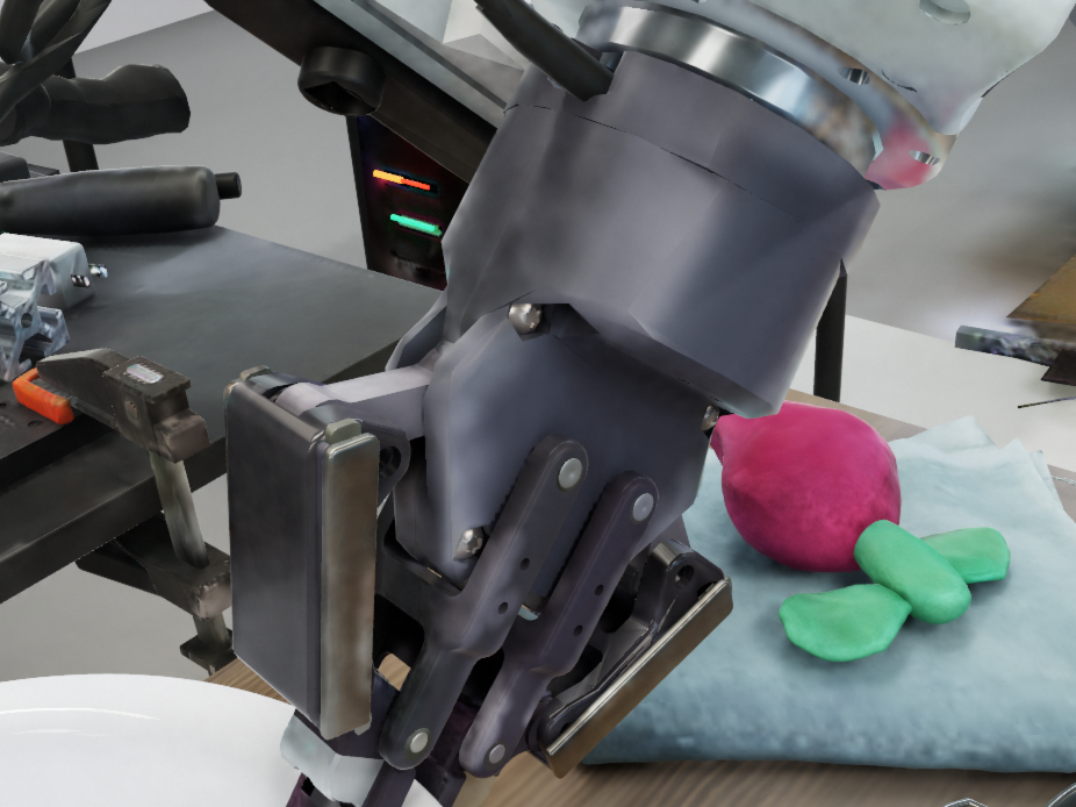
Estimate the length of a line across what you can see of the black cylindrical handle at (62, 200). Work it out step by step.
Actual size ≈ 3.2 cm
Opposite edges: (61, 174), (65, 235)
Size in pixels = √((65 - 61)² + (235 - 174)²) = 61 px
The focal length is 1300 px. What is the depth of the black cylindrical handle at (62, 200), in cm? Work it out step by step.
Depth = focal length · actual size / size in pixels = 1300 · 3.2 / 61 = 68.2 cm
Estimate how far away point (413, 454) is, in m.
0.24
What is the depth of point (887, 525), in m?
0.39
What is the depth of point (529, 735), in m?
0.28
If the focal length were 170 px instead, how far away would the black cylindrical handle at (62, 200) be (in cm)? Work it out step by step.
Depth = focal length · actual size / size in pixels = 170 · 3.2 / 61 = 8.9 cm
